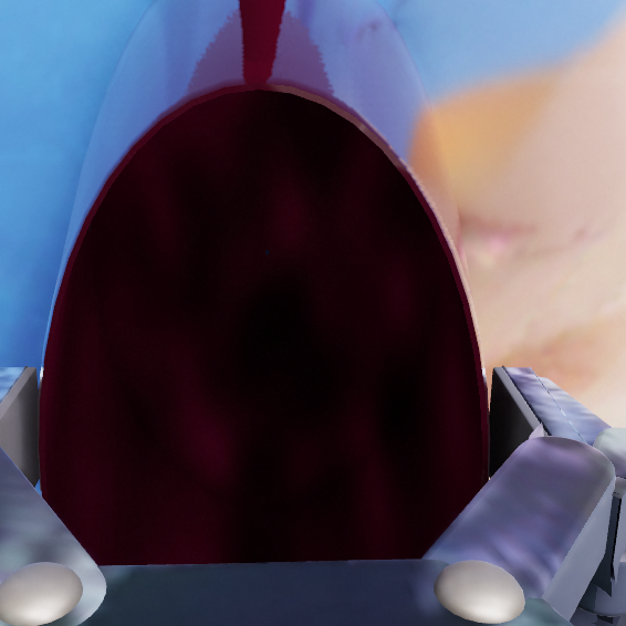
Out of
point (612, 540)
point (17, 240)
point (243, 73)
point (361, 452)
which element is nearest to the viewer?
point (612, 540)

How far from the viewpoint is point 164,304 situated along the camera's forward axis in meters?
0.27

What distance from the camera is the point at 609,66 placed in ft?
0.83

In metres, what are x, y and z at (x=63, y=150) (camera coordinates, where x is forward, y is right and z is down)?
(0.252, -0.076, -0.050)

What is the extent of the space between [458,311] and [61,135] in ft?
0.45

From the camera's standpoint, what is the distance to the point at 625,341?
0.923 ft

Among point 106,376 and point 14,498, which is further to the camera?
point 106,376

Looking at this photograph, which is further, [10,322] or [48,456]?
[10,322]

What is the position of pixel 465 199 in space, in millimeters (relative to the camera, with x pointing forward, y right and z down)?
(263, 47, -35)

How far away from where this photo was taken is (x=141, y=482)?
0.24 m

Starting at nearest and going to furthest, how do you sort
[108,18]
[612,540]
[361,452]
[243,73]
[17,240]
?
[612,540] → [243,73] → [108,18] → [17,240] → [361,452]

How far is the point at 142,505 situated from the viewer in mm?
225

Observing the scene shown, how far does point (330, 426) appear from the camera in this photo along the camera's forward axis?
11.08 inches

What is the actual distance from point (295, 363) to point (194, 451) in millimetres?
47

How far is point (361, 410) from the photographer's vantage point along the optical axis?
280 millimetres

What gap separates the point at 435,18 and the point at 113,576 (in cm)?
21.6

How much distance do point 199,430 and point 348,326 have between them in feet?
0.20

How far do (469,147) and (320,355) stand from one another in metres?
0.08

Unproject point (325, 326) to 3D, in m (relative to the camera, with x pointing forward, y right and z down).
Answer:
(0.270, 0.004, 0.004)

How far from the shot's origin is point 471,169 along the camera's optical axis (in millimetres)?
260

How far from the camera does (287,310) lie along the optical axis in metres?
0.27

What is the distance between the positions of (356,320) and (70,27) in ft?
0.41

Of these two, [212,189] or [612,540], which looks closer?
[612,540]
